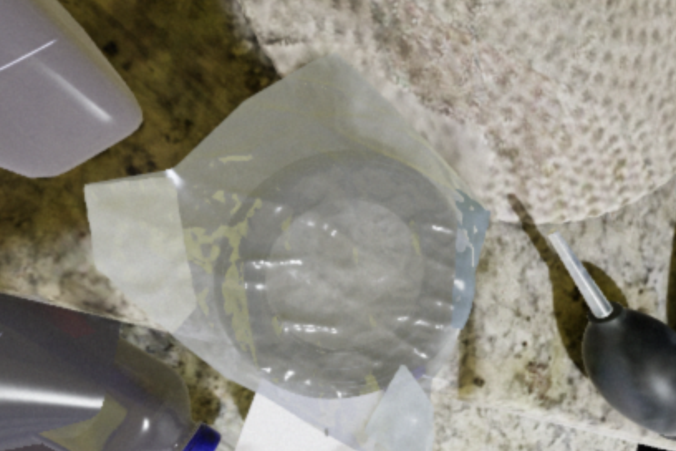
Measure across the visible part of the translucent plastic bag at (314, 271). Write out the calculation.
True span ≈ 15.8 cm
Opposite edges: (220, 374), (430, 146)
Span in the image = √((430 − 220)² + (374 − 146)²) = 310 px
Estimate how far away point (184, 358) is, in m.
0.279
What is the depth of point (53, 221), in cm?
16.3
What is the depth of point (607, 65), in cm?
22.2
